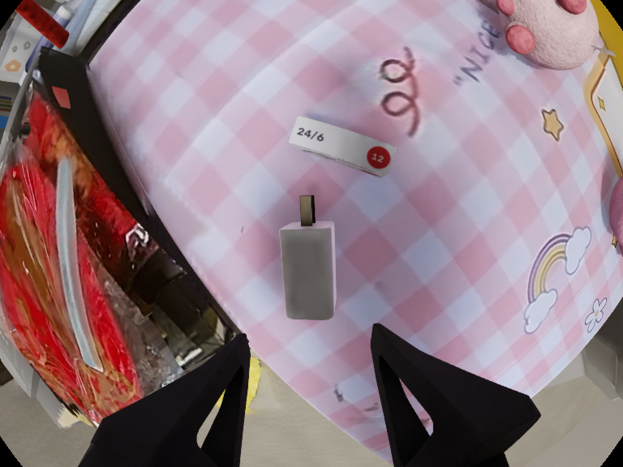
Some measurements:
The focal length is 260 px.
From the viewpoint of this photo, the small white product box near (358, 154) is 0.119 metres away.
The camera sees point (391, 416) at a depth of 0.077 metres.
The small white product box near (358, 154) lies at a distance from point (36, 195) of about 0.234 metres.
